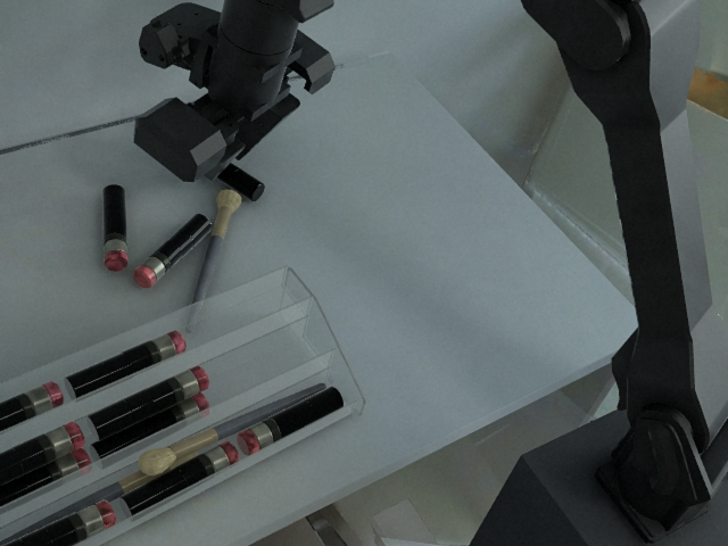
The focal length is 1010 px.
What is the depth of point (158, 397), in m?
0.661
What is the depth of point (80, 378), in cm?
65.0
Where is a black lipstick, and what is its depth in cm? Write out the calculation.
Location: (176, 481)
Edge pixels: (121, 508), (183, 476)
Apparent size = √((183 − 121)² + (508 − 476)²) = 70 px
Actual size ≈ 4.3 cm
Distance = focal length × actual size / apparent size = 1010 × 4.3 / 70 = 62.0 cm
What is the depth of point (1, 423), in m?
0.621
